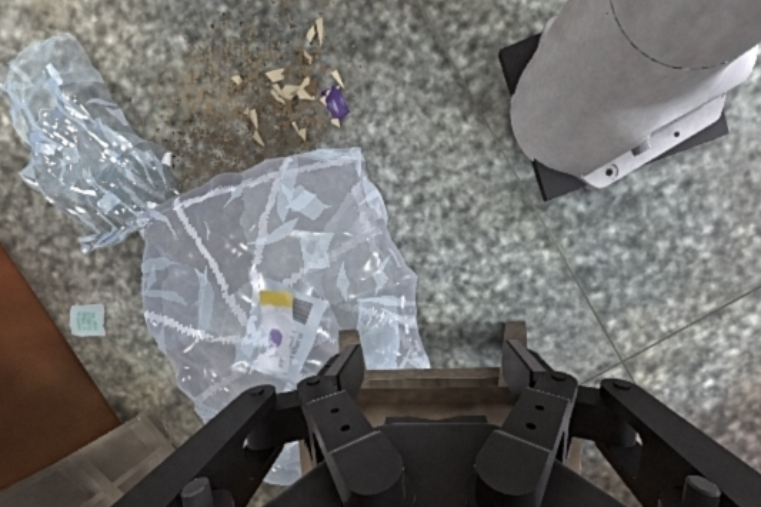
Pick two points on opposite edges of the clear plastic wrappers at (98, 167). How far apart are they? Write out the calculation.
Actual span ≈ 23.6 cm
Edge pixels: (11, 60), (146, 226)
Span in pixels = √((146 - 11)² + (226 - 60)²) = 214 px
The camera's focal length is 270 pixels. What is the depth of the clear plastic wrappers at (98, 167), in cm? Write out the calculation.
Distance from the camera = focal length × actual span / span in pixels = 270 × 23.6 / 214 = 29.8 cm
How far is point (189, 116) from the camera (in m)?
0.322
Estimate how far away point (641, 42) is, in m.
0.162
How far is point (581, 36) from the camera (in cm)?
19.3
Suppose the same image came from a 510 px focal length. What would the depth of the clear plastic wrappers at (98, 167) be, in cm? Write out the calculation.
Distance from the camera = focal length × actual span / span in pixels = 510 × 23.6 / 214 = 56.2 cm
